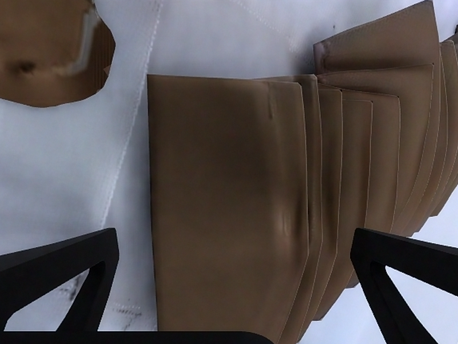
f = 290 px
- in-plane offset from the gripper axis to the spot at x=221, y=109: Left by 0.6 cm, up by 5.2 cm
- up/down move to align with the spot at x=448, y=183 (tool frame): Down by 2.0 cm
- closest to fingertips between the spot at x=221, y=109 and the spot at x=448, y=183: The spot at x=221, y=109
